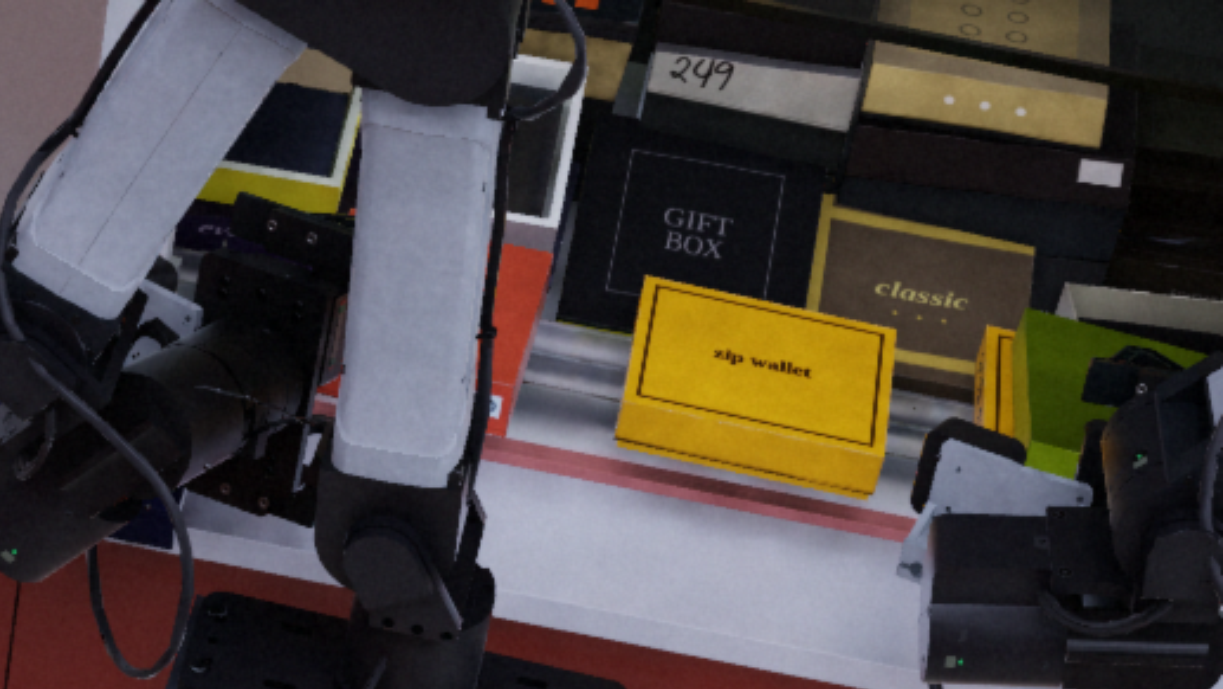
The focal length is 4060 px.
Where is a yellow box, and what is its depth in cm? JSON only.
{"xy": [767, 420], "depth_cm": 194.0}
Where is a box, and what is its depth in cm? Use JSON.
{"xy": [710, 69], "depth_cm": 208.0}
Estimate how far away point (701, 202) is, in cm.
208.7
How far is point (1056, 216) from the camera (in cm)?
210.6
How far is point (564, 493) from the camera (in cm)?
198.8
